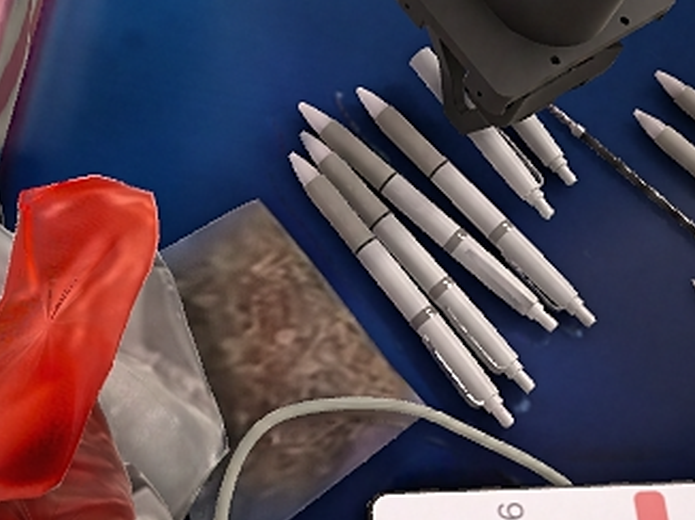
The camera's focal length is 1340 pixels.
Along the viewing direction, how far away is the spot at <24, 310>, in mm?
393 millimetres
What's the distance to the spot at <593, 28> from the camera position, in mm?
502 millimetres
Please compute the straight-line distance between the white charging cable @ <391, 405> and the spot at <67, 284>. (in mm)
178 millimetres
Please tell me the depth of the spot at <284, 380> as seen from the camera. (in mm)
539 millimetres
